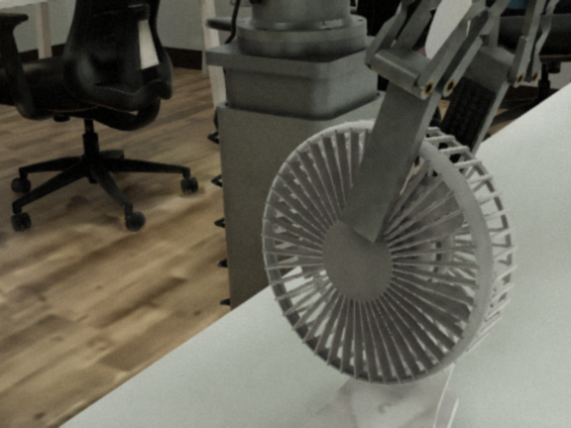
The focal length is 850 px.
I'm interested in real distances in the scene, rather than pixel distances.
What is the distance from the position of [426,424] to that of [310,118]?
1.467ft

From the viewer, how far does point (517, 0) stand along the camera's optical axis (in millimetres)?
372

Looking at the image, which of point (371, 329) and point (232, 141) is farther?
point (232, 141)

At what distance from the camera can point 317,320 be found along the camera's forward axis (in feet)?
1.441

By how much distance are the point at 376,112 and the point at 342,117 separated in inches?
2.80

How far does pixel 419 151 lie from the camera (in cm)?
38.5

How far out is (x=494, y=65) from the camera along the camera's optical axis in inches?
16.17

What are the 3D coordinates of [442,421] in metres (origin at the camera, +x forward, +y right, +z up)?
(0.474, 0.088, -0.117)

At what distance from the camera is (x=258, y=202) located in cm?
89.3

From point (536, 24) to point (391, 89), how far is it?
3.16 inches

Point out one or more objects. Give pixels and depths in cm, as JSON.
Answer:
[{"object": "small white desk fan", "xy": [429, 216], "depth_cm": 40.9}]

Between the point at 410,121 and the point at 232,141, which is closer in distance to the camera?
the point at 410,121

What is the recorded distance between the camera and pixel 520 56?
0.398 metres

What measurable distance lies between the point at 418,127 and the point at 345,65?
46.3 cm

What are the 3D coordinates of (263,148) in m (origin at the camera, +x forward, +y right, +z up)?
(0.865, -0.023, 0.067)

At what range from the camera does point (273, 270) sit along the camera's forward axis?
0.460 m

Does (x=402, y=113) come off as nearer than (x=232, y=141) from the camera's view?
Yes

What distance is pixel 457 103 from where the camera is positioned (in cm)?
42.5
